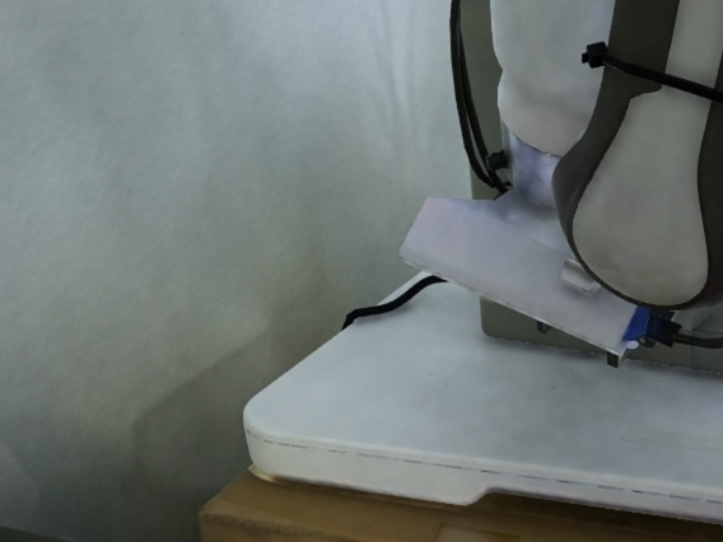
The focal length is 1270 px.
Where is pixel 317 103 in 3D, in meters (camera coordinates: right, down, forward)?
(-0.045, -0.173, 1.317)

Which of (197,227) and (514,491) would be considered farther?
(197,227)

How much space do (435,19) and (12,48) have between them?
72.7cm

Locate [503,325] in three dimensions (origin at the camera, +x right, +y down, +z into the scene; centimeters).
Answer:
(10.2, 3.9, 91.0)

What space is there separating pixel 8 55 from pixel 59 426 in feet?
0.945

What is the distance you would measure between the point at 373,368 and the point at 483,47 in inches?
9.24

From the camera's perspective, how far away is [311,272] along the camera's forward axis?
1.326m

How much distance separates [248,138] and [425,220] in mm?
549

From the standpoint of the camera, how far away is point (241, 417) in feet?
4.024

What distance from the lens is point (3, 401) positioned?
3.100 feet

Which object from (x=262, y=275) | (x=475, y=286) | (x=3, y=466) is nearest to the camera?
(x=475, y=286)

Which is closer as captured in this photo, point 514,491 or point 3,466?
point 514,491

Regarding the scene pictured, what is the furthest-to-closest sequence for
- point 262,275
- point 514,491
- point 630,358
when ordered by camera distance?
point 262,275, point 630,358, point 514,491

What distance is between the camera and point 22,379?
961 millimetres

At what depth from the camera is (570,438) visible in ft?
2.485

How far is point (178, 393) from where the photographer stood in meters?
1.136

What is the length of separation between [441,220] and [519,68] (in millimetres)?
109

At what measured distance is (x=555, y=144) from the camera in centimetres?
63.7

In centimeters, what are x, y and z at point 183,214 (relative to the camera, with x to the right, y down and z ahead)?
(-15.6, -5.0, 112.6)

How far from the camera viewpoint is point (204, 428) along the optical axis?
117.3 centimetres

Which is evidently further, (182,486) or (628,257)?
(182,486)

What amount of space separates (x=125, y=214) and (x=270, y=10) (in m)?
0.288

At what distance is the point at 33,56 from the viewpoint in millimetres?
951
